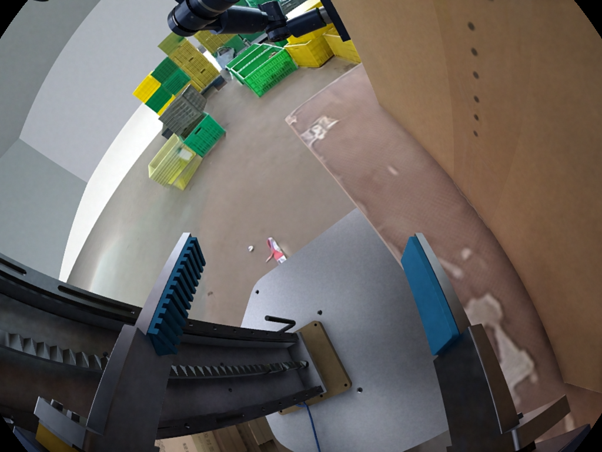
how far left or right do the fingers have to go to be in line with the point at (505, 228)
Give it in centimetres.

Right: 12.8 cm.

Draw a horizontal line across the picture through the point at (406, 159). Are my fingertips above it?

No.

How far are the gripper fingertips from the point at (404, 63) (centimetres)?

13.7 cm.

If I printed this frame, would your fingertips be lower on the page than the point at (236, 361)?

No.

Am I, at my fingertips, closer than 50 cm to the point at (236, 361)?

Yes.

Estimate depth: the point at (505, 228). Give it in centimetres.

11.6 cm.

